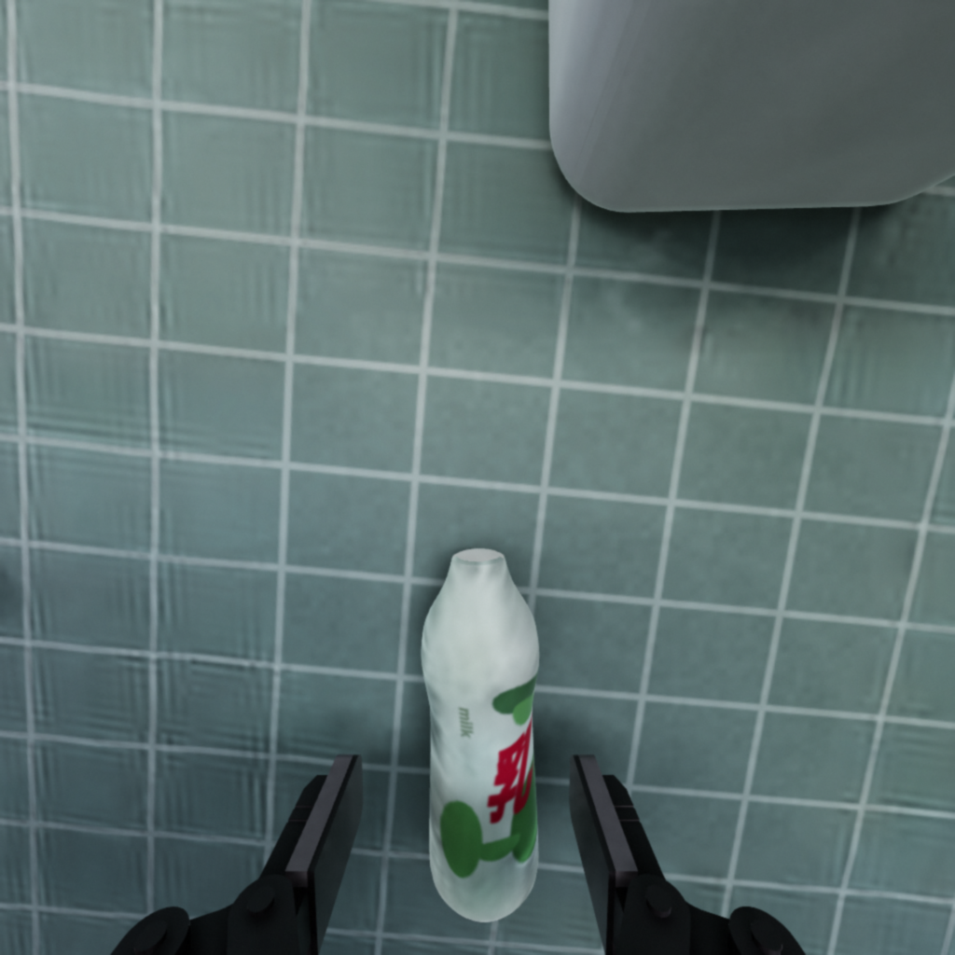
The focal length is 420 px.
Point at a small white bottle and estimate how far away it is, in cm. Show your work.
Position in the image: (478, 719)
Endpoints: (480, 548), (480, 922)
Span in the image = 922 - 548 = 374 px
Actual span ≈ 11.5 cm
Distance = focal length · actual span / span in the image = 420 · 11.5 / 374 = 12.9 cm
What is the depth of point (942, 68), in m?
0.08
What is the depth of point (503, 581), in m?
0.13
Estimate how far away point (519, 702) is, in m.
0.13
